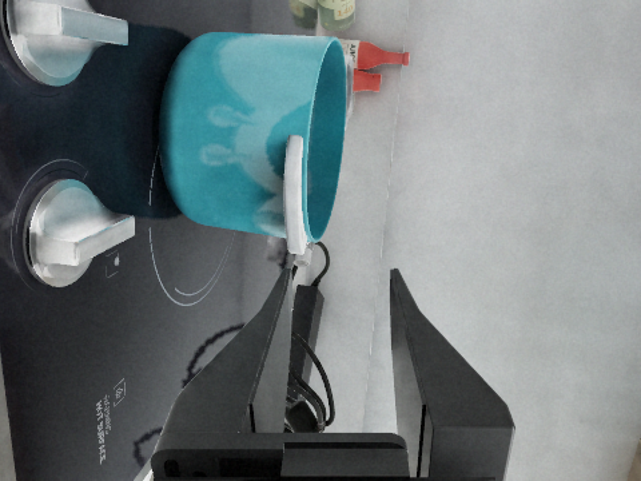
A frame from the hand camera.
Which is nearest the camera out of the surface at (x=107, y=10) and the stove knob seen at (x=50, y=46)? the stove knob seen at (x=50, y=46)
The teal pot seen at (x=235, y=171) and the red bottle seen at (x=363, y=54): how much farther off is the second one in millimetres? 350 millimetres
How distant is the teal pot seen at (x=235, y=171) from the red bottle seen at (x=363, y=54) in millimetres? 405 millimetres
